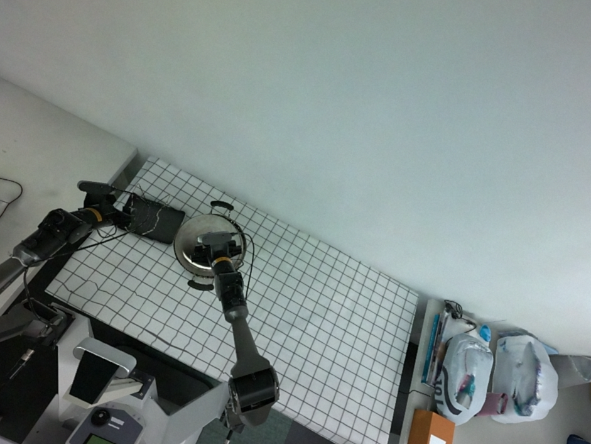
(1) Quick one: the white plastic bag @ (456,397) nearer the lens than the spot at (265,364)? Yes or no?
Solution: No
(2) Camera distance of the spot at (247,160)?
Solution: Approximately 42 in
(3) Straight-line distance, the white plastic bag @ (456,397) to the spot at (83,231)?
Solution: Approximately 47 in
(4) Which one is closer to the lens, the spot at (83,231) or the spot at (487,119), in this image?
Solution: The spot at (487,119)
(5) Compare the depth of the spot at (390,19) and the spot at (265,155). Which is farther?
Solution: The spot at (265,155)
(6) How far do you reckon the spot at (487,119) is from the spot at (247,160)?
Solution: Approximately 27 in
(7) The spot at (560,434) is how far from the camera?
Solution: Approximately 51 in
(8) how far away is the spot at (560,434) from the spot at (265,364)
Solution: Approximately 54 in
